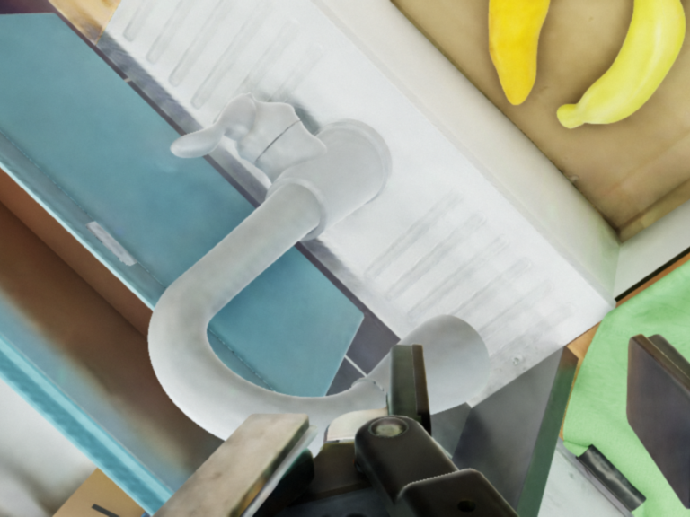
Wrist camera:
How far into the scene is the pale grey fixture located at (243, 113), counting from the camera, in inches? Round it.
15 inches.
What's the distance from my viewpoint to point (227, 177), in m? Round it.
0.46 meters.
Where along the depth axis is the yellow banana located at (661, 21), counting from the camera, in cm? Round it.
39 centimeters.
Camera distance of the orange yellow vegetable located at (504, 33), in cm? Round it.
43 centimeters.
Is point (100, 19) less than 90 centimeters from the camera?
Yes.
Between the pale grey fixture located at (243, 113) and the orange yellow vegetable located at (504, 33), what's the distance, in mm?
164 millimeters.
